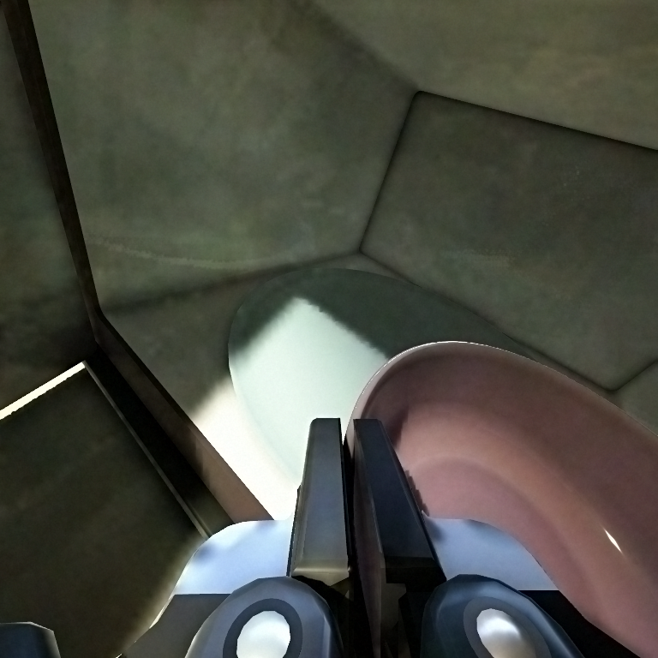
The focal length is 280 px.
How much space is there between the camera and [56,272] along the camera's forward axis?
0.17 metres

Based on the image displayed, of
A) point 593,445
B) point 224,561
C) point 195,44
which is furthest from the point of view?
point 195,44

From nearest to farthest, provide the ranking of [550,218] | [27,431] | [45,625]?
[45,625] < [27,431] < [550,218]

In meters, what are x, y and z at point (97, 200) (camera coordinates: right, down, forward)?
(-0.137, -0.076, 0.167)

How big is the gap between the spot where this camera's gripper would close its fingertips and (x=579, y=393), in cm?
9.1

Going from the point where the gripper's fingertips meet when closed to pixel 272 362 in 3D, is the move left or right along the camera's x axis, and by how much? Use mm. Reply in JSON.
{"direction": "left", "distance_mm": 45}

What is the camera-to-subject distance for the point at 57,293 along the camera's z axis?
17.7 centimetres

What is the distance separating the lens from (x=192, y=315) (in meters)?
0.23

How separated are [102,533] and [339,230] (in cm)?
36.3

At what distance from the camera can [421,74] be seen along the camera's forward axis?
0.862ft

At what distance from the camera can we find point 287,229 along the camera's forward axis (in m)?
0.30

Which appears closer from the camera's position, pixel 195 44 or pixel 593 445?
pixel 593 445

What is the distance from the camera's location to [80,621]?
0.13 meters

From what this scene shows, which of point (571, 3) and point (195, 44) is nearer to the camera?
point (571, 3)

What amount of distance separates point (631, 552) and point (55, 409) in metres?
0.31

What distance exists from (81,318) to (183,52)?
180mm

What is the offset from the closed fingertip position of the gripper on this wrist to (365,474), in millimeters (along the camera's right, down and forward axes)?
(1, -8, -23)

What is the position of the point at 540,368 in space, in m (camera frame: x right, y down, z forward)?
(0.077, 0.014, 0.103)

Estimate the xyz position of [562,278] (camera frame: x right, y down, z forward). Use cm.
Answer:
(25.7, -5.6, 31.0)

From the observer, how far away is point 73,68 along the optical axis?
0.434ft

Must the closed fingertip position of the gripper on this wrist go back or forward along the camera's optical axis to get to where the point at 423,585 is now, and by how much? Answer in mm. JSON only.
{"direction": "back", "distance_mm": 38}

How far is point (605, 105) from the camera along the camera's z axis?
7.34 inches

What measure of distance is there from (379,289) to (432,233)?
0.369 feet

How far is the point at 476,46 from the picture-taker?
0.17 metres

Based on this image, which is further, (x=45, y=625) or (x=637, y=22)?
(x=45, y=625)

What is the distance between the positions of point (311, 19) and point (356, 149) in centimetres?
12.5

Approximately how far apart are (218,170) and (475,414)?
23.1 centimetres
